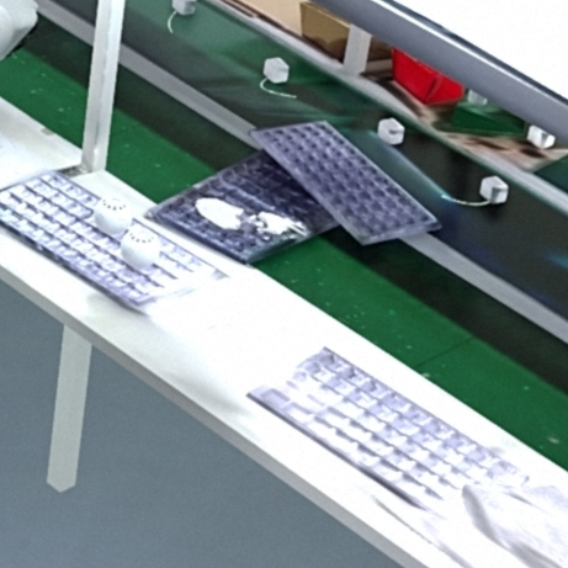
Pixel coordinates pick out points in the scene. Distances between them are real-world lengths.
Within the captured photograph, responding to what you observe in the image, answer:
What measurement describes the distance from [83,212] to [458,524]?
3.138ft

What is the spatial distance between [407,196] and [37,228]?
0.698m

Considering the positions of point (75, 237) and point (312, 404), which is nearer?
point (312, 404)

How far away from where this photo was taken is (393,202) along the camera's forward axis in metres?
4.114

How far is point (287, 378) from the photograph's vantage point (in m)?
3.596

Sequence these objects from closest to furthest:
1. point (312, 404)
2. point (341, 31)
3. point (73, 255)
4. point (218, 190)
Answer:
1. point (312, 404)
2. point (73, 255)
3. point (218, 190)
4. point (341, 31)

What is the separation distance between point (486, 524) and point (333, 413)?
0.331 meters

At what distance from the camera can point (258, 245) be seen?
3.927m

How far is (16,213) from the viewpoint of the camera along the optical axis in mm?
3887

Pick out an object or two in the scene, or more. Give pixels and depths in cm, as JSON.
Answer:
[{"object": "pale purple gridded tray", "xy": [366, 403], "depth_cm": 358.2}]

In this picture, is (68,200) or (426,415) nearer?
(426,415)

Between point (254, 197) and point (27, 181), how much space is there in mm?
399

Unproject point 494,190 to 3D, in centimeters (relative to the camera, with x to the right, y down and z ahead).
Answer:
(38.3, -17.0, 417.5)

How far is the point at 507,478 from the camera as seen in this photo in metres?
3.470

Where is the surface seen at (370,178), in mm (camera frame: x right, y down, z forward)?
(157, -192, 4174)

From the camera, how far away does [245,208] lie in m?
4.019

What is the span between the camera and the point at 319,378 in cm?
361.9

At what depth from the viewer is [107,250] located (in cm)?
383.3
